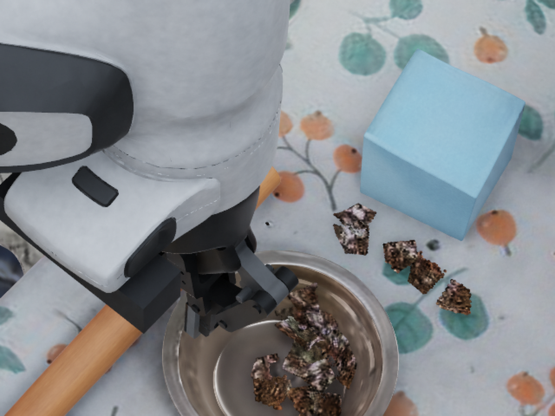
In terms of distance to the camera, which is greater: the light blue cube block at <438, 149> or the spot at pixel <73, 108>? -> light blue cube block at <438, 149>
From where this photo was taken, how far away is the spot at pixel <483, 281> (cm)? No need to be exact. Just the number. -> 131
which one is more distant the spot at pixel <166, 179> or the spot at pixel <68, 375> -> spot at pixel <68, 375>
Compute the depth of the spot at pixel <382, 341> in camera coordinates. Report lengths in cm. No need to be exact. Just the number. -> 125
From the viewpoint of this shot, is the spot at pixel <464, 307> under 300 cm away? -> yes
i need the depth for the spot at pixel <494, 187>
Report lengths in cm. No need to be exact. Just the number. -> 134
